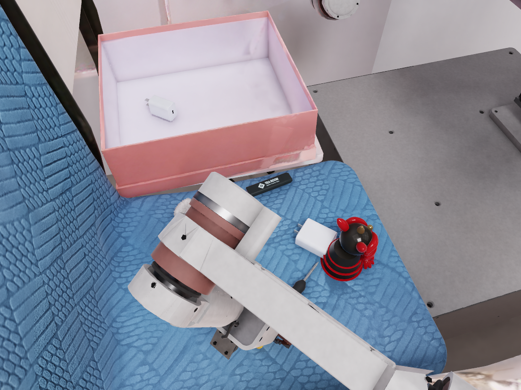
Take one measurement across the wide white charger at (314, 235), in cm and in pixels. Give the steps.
Physical span ≈ 4.5 cm
Edge pixels: (306, 250), (320, 224)
Span in pixels = √((320 - 306)² + (250 - 224)²) = 30 px
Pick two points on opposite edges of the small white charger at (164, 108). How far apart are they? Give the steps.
Physical span ≈ 5.7 cm
Edge pixels: (148, 102), (176, 113)
Span in pixels = √((176 - 148)² + (113 - 102)²) = 30 px
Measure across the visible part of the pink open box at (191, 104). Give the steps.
Physical span ≈ 35.5 cm
Edge pixels: (100, 118), (306, 87)
Span in pixels = √((306 - 100)² + (118 - 87)²) = 208 px
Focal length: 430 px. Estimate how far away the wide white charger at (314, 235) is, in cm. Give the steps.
Depth = focal length × physical span / span in pixels = 430 × 4.5 / 30 = 64.5 cm
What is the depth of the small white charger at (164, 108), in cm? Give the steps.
Depth = focal length × physical span / span in pixels = 430 × 5.7 / 30 = 81.7 cm
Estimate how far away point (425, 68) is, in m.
1.030
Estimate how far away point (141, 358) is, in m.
0.557
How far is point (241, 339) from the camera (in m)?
0.378
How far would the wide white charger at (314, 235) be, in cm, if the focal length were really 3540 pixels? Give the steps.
Depth = focal length × physical span / span in pixels = 3540 × 4.5 / 30 = 531.0 cm
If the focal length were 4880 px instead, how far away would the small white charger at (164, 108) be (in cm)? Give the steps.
Depth = focal length × physical span / span in pixels = 4880 × 5.7 / 30 = 927.2 cm
